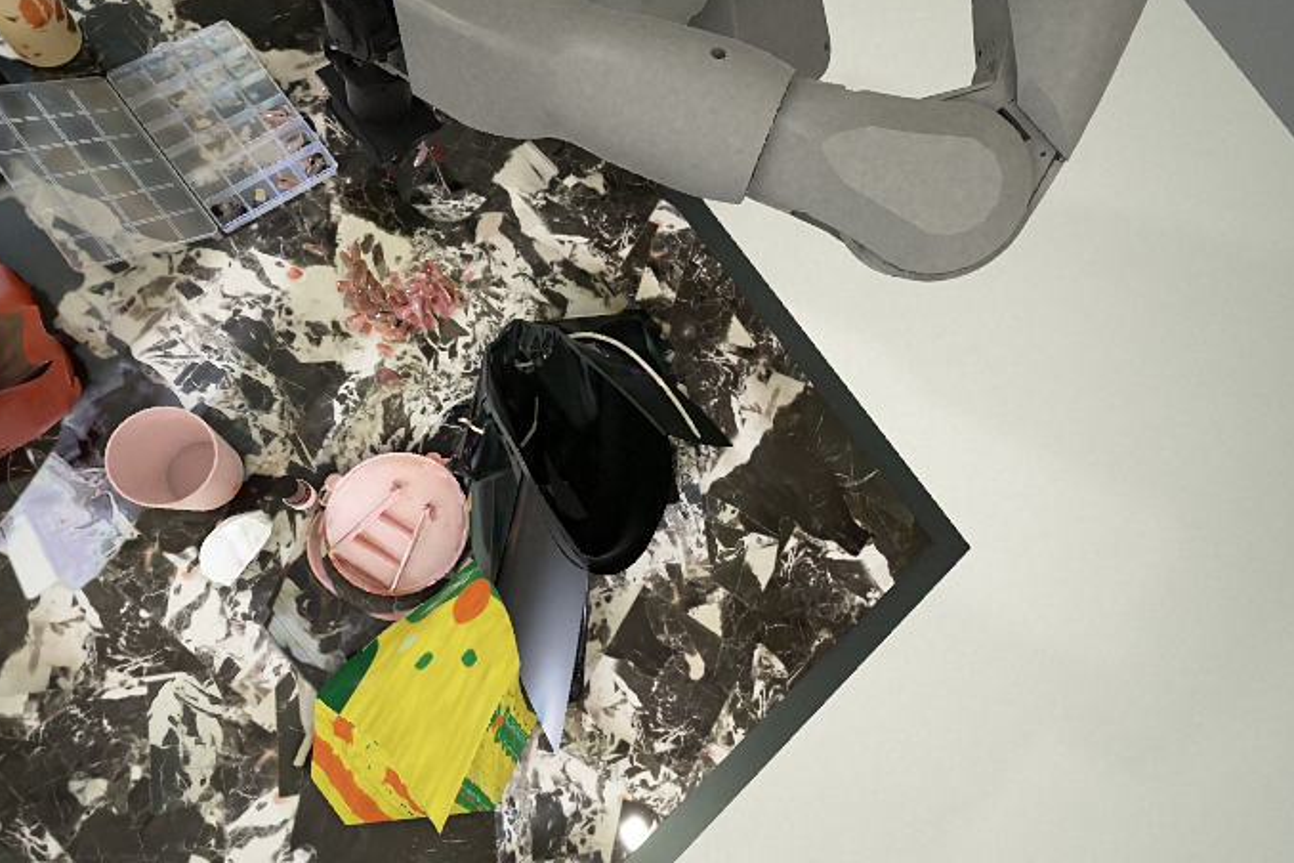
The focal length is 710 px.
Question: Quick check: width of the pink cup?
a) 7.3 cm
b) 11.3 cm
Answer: b

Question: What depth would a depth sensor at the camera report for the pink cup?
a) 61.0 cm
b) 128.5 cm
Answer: a

